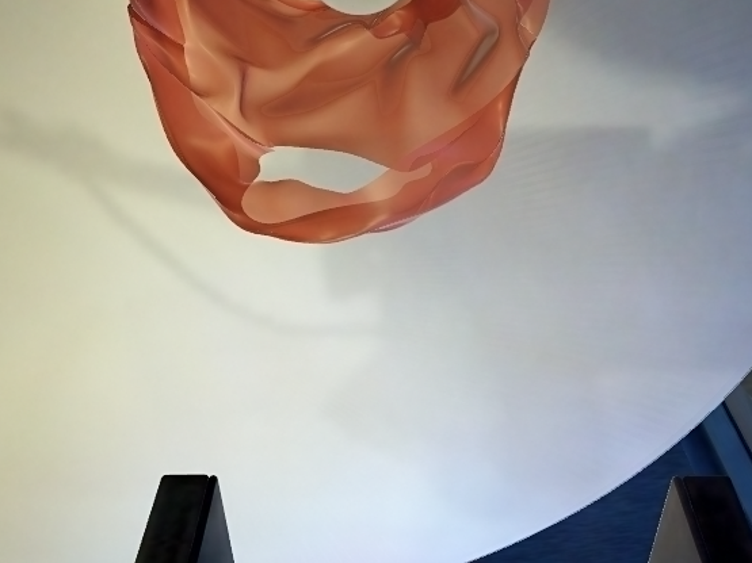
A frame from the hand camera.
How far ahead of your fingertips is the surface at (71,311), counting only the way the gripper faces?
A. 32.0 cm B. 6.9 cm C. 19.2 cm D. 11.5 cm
A. 32.0 cm

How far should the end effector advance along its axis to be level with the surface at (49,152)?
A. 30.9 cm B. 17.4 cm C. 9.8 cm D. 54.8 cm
A. 30.9 cm

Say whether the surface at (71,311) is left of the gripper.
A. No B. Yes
B. Yes

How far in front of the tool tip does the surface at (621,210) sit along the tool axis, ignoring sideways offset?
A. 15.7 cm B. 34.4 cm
B. 34.4 cm

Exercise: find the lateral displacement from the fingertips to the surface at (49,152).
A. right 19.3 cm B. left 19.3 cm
B. left 19.3 cm

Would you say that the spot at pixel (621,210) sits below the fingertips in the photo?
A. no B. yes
A. no

